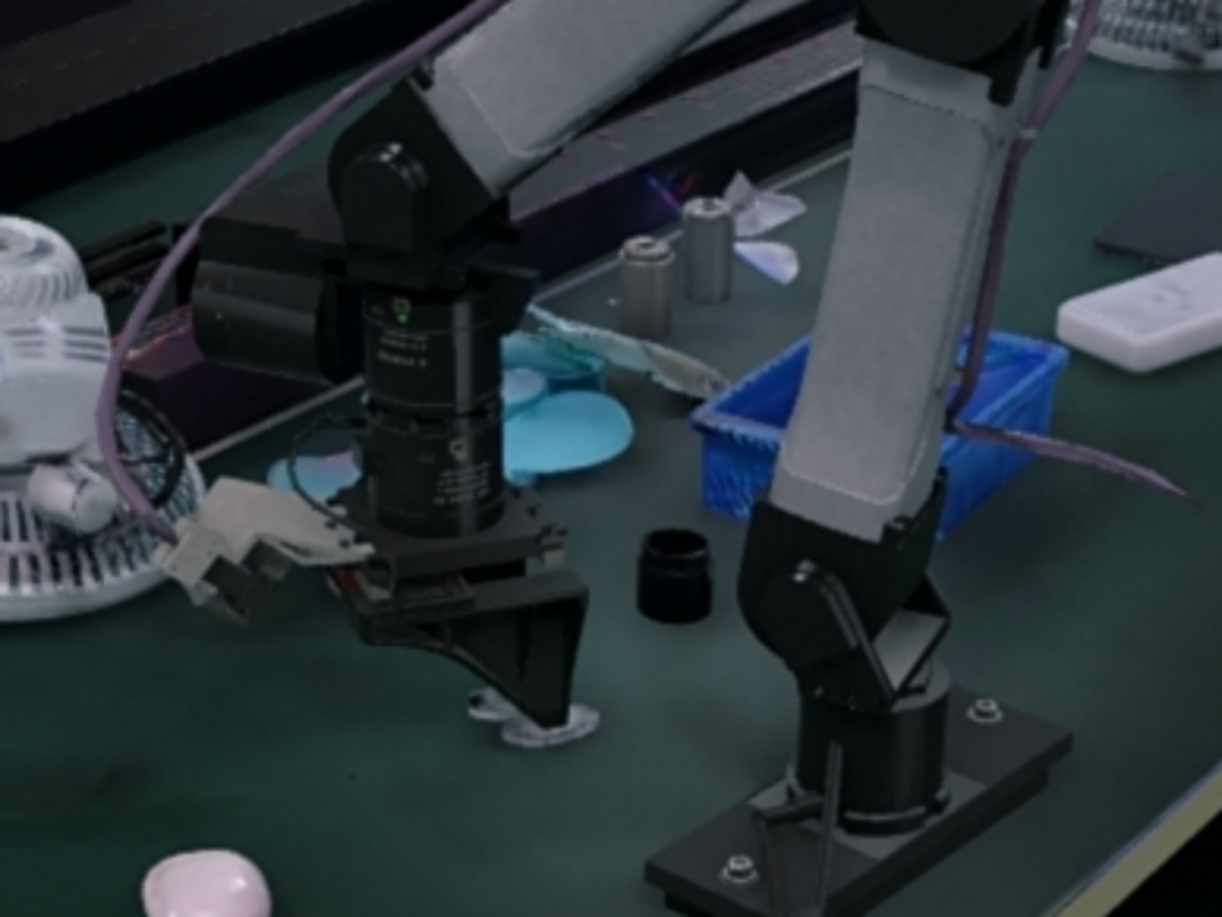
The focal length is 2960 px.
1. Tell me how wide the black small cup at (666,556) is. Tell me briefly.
Roughly 0.04 meters.
